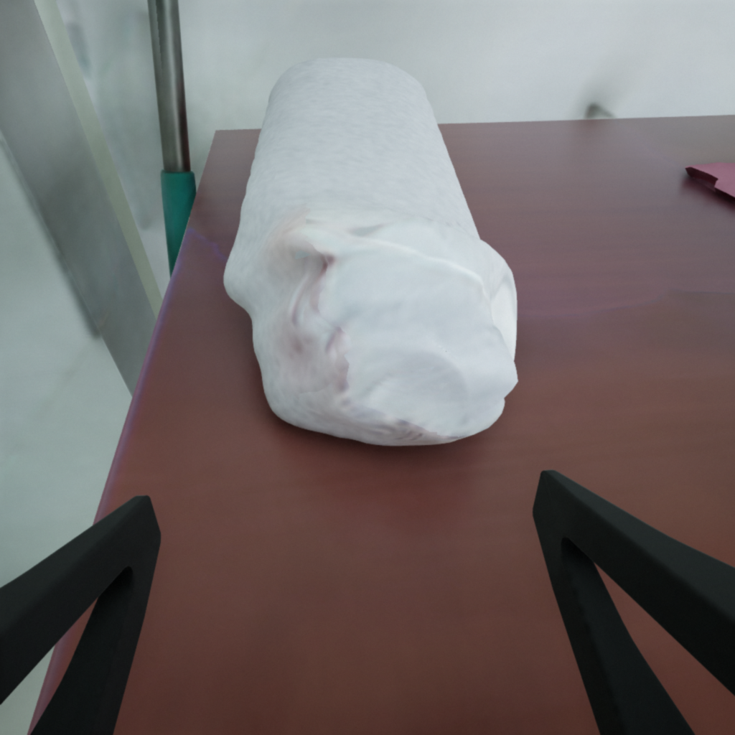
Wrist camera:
Q: please estimate depth for the rolled white towel at 339,217
(Unit: millimetres) Number only.
A: 182
Q: Tell me the distance from the viewpoint to the flat pink cloth at 719,184. (Unit: millimetres) Number only.
A: 401
Q: Estimate the camera's range to pixel 363,182. (Unit: millimetres) Number only.
A: 220
Q: Is it the case that pixel 54,413 is closer to the camera than pixel 130,571? (yes/no)
A: no
Q: Roughly how far is pixel 54,413 from the flat pink cloth at 719,184 in the actual scene in millimetres? Number only.
A: 687
Q: Distance from the rolled white towel at 339,217 to pixel 130,571 in millimetres? Number only.
A: 133
Q: Distance between pixel 604,643 and pixel 682,48 please
(Unit: millimetres) Number only.
A: 636
